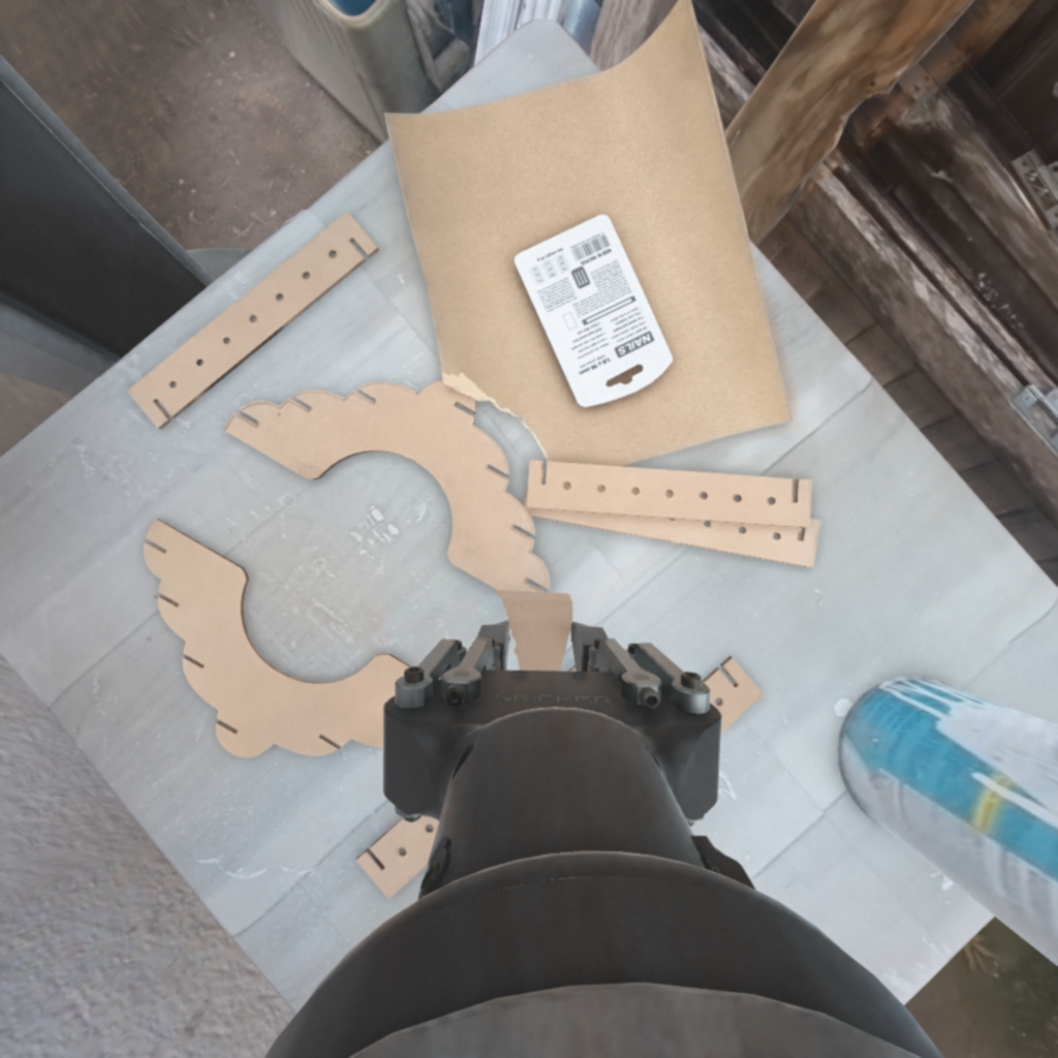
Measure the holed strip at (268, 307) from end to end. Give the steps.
Real size ≈ 20.0 cm
Edge pixels: (142, 411), (363, 230)
Apparent size = √((363 - 142)² + (411 - 230)²) = 286 px
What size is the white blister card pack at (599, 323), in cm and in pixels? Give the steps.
Real size ≈ 12.1 cm
Edge pixels: (559, 234), (631, 393)
Apparent size = √((631 - 559)² + (393 - 234)²) = 175 px
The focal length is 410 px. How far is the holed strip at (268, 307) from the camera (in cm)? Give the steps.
Depth = focal length · real size / apparent size = 410 · 20.0 / 286 = 28.7 cm
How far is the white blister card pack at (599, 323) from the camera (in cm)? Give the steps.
Depth = focal length · real size / apparent size = 410 · 12.1 / 175 = 28.3 cm
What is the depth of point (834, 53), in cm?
38.4
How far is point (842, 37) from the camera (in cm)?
37.6
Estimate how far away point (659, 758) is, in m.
0.09
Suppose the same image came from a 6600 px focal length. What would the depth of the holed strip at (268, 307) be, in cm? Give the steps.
Depth = focal length · real size / apparent size = 6600 · 20.0 / 286 = 461.5 cm
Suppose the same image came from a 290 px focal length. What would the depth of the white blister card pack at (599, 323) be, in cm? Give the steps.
Depth = focal length · real size / apparent size = 290 · 12.1 / 175 = 20.1 cm
